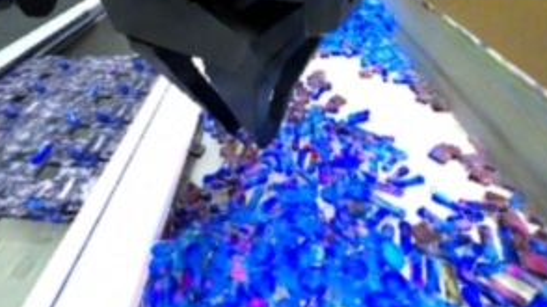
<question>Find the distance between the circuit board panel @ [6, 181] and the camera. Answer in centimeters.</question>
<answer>16.9cm</answer>
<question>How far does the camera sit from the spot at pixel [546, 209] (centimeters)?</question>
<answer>17.2cm</answer>
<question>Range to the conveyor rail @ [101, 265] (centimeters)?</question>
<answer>13.2cm</answer>
